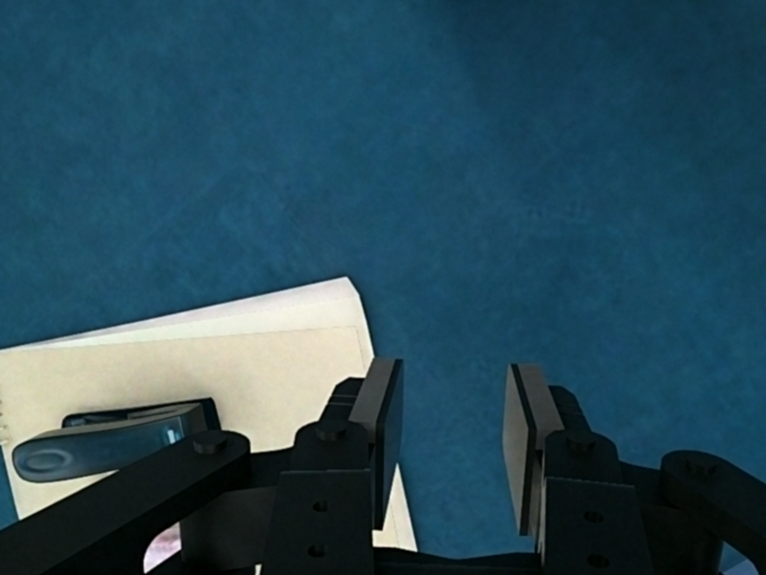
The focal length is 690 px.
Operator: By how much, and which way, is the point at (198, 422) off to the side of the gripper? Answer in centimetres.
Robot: left: 15.7
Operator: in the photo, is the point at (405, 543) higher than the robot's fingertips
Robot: no
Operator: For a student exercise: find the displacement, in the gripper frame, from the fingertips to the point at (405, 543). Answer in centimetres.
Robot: left: 3.1; down: 19.1; forward: 22.7
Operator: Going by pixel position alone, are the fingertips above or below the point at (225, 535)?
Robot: above
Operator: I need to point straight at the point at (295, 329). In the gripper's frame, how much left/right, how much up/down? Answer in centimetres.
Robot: left: 9.7; down: 6.2
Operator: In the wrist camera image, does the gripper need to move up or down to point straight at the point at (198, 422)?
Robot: down
